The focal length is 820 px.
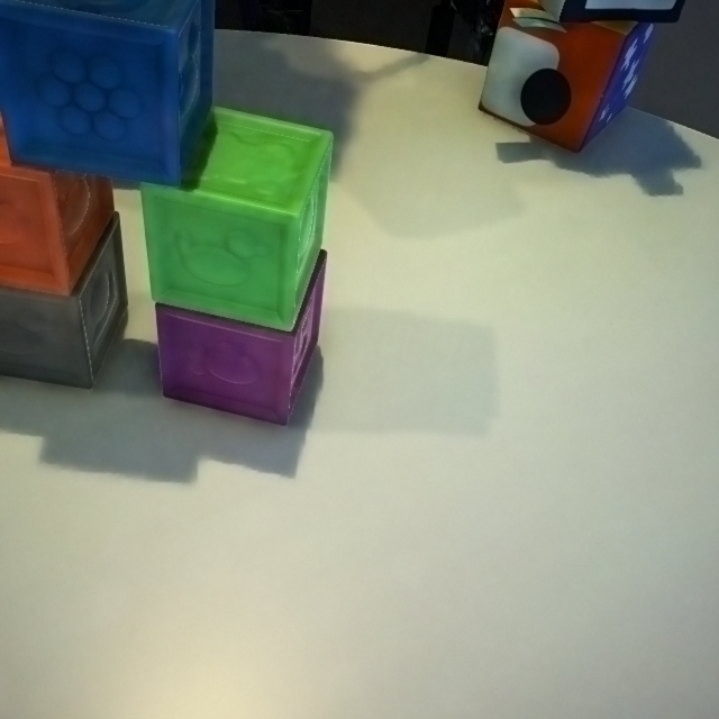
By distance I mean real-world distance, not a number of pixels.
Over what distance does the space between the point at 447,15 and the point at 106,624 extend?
69.8 cm

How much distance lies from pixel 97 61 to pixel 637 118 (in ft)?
1.392

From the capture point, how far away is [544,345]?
0.395 meters

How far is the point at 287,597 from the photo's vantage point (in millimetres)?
291

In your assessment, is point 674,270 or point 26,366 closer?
point 26,366

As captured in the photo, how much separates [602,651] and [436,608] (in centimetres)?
6.0

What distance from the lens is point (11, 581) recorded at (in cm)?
28.2

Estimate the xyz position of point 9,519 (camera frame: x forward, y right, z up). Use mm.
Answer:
(297, -126, -58)

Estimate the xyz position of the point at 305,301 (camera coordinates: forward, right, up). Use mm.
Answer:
(315, -21, 22)

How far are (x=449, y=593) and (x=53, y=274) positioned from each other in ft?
0.605

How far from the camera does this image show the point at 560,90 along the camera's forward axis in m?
0.497

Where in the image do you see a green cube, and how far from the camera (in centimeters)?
(244, 202), 26.5 centimeters

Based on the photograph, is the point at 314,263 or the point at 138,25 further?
the point at 314,263

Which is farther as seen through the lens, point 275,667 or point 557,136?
point 557,136

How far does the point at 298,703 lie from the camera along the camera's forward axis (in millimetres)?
266

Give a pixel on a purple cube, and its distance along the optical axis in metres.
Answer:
(193,349), 0.320 metres

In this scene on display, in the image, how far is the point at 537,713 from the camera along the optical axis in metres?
0.274

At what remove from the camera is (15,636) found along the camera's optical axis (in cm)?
26.9

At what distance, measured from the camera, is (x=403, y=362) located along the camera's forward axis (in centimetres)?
37.6
